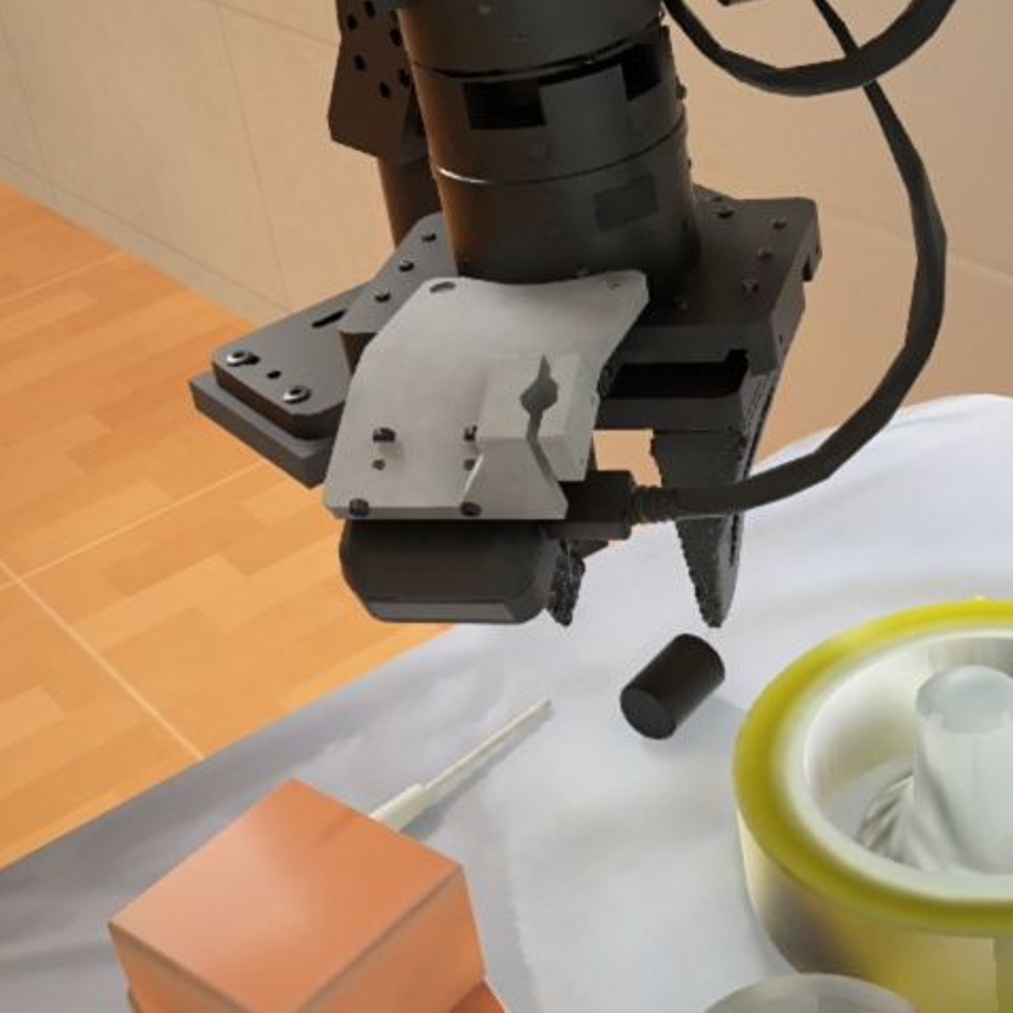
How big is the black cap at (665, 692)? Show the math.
Actual size ≈ 3.0 cm
Edges: (632, 726), (711, 647)
Size in pixels = √((711 − 632)² + (726 − 647)²) = 112 px
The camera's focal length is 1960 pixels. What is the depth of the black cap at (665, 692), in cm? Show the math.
Distance = focal length × actual size ÷ size in pixels = 1960 × 3.0 ÷ 112 = 52.5 cm
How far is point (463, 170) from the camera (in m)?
0.422
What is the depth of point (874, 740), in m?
0.493
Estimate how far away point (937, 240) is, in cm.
41.1
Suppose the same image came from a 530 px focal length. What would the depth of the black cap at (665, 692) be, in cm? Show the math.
Distance = focal length × actual size ÷ size in pixels = 530 × 3.0 ÷ 112 = 14.2 cm
